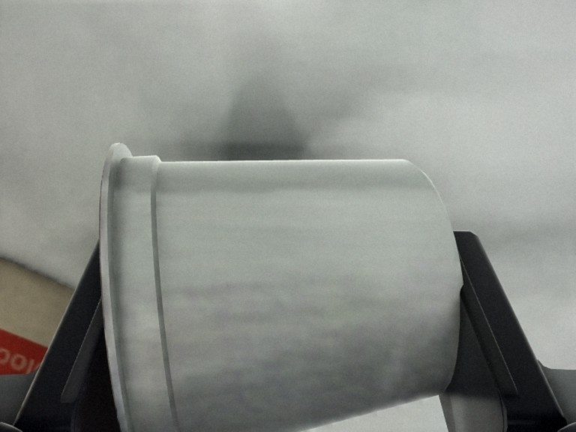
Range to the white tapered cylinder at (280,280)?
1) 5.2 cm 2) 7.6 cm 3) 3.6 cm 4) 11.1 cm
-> 2) 7.6 cm
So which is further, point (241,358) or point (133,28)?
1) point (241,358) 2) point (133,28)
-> 2) point (133,28)
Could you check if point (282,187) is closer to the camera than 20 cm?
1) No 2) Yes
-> 2) Yes
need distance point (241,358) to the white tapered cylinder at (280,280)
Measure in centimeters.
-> 1.0 cm.
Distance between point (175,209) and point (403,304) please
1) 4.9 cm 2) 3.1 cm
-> 2) 3.1 cm
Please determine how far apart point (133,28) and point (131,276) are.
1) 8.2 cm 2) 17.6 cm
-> 1) 8.2 cm
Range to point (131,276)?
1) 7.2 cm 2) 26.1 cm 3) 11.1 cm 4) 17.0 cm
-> 1) 7.2 cm
